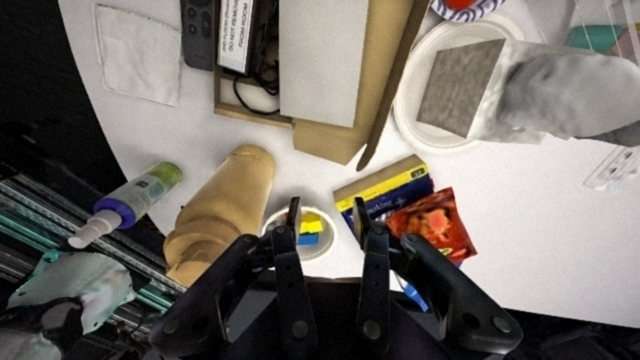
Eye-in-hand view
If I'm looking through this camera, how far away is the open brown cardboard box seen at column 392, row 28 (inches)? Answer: Somewhere near 10.3 inches.
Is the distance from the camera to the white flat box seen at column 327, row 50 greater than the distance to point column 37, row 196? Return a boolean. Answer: false
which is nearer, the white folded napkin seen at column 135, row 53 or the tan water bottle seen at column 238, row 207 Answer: Pretty sure it's the tan water bottle.
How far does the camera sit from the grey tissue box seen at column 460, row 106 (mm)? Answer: Approximately 290 millimeters.
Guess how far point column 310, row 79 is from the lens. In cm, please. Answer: Point column 310, row 79 sits about 30.1 centimeters away.
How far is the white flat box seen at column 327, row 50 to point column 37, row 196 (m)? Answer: 0.573 meters
